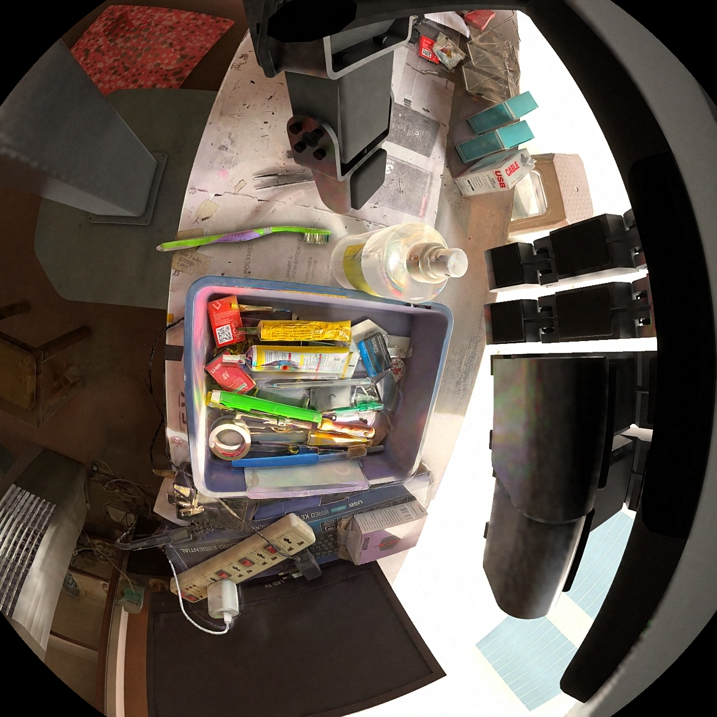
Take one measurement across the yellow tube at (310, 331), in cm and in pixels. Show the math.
Real size ~ 12.6 cm
Opposite edges: (238, 331), (350, 331)
Size in pixels = 350 - 238 = 112 px
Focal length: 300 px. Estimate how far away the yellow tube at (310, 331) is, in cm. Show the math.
Distance from the camera = focal length * real size / size in pixels = 300 * 12.6 / 112 = 33.8 cm
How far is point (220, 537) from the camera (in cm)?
35.9
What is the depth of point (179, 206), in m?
0.543
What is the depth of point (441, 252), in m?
0.194
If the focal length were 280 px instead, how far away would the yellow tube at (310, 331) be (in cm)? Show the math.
Distance from the camera = focal length * real size / size in pixels = 280 * 12.6 / 112 = 31.5 cm
